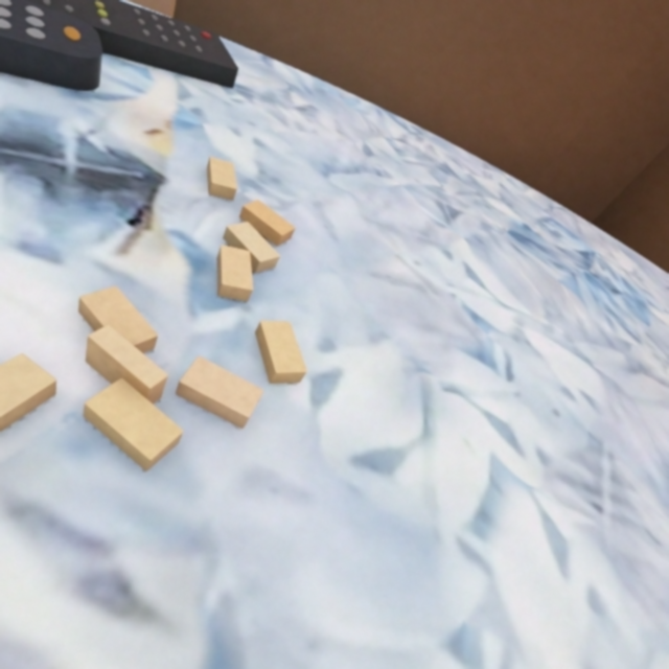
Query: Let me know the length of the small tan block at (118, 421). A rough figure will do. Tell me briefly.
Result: Around 2 centimeters long.
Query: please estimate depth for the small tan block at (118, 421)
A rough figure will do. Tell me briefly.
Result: About 10 centimeters from the camera.
